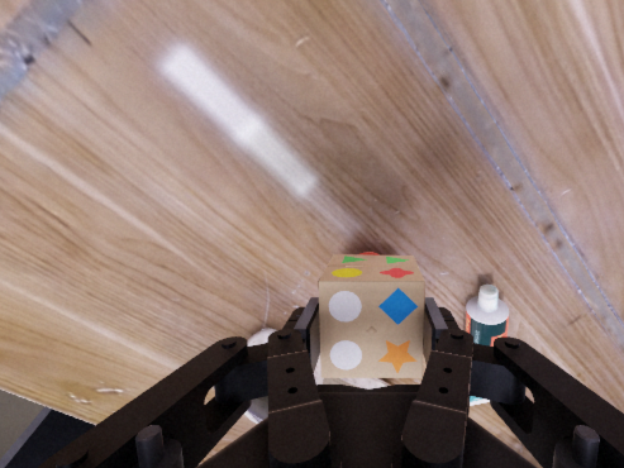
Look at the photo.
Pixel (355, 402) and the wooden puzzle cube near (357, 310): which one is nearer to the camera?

pixel (355, 402)

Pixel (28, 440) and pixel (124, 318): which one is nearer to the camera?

pixel (124, 318)

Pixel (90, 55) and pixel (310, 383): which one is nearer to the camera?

pixel (310, 383)

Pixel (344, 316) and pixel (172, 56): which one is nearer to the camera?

pixel (344, 316)

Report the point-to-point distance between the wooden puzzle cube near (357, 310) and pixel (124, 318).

245 millimetres

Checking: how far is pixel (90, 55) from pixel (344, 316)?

221 millimetres

